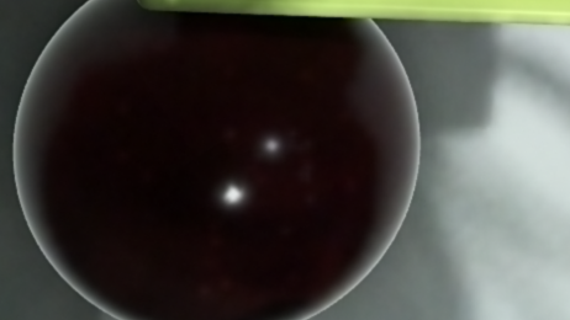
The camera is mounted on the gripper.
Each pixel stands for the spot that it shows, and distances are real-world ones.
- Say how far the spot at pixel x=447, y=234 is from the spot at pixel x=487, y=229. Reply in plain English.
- roughly 0.7cm
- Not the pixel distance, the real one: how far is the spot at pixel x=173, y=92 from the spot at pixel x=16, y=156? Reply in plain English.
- About 2.7cm, straight-line.
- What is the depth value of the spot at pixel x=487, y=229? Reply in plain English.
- 19.7cm.
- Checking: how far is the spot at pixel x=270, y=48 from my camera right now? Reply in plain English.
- It's 14.0cm away.
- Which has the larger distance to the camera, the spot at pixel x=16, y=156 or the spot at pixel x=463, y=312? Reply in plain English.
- That's the spot at pixel x=463, y=312.
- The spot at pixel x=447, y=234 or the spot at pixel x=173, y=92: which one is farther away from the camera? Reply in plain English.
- It would be the spot at pixel x=447, y=234.
